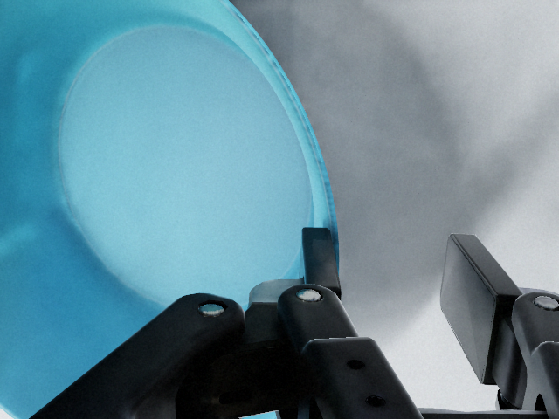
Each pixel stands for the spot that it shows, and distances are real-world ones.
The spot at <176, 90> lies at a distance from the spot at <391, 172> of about 9 centimetres.
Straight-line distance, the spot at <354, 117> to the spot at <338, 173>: 2 centimetres.
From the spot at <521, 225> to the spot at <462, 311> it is 7 centimetres.
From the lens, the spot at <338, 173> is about 24 centimetres away.
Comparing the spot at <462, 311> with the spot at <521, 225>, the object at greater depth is the spot at <521, 225>.
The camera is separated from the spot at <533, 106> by 20 centimetres.
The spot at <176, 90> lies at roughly 25 centimetres from the camera.
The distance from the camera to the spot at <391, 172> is 23 centimetres.
